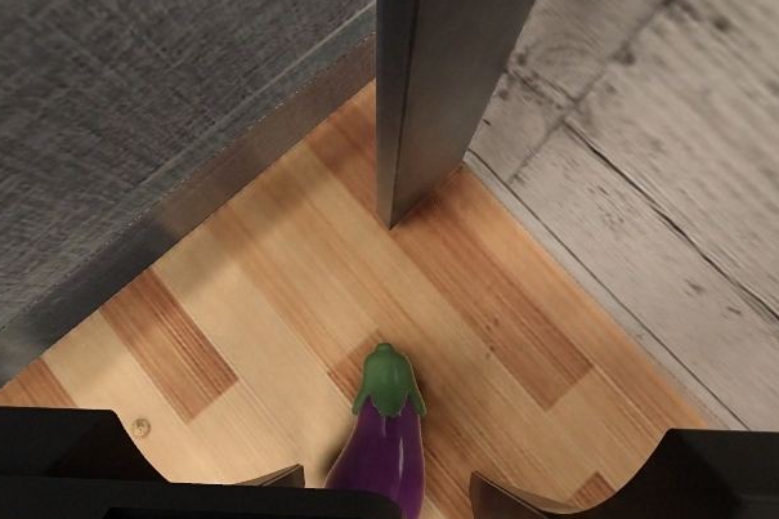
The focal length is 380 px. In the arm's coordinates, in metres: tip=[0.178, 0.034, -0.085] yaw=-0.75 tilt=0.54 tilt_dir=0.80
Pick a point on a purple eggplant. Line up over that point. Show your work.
Purple eggplant: at (398, 408)
Where the gripper would land: (386, 467)
Offset right in the image ≈ 0.004 m
Offset up in the image ≈ 0.027 m
Image right, in the arm's axes = (cos(yaw), sin(yaw)) = (cos(-0.75), sin(-0.75)) = (0.732, -0.682)
Image up, in the arm's axes = (-sin(yaw), cos(yaw)) = (0.682, 0.732)
Move = offset right × image right + offset up × image up = 0.004 × (0.732, -0.682) + 0.027 × (0.682, 0.732) = (0.021, 0.017) m
Target = tip + move = (0.178, 0.034) + (0.021, 0.017) = (0.199, 0.051) m
Distance to move = √(0.021² + 0.017²) = 0.027 m
Already lined up (within 0.02 m)? 0.027 ≥ 0.02, so no
